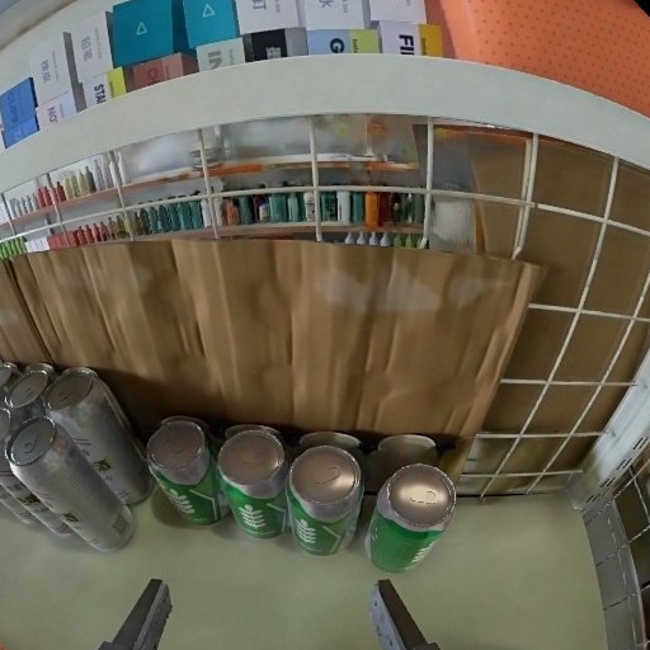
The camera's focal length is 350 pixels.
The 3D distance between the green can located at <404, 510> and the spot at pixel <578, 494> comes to 263 mm.
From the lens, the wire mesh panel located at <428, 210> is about 183 mm away.
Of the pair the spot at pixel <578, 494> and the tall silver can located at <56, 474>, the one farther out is the spot at pixel <578, 494>.
